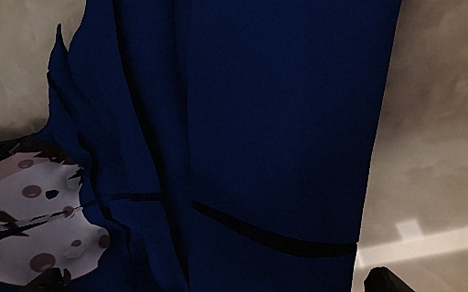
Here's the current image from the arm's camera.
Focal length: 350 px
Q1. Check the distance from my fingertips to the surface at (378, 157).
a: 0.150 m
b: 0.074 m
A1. b

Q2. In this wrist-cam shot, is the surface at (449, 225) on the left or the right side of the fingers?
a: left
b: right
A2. b

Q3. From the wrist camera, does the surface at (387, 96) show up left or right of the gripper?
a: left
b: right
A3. b

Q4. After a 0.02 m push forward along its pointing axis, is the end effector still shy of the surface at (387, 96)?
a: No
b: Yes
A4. b

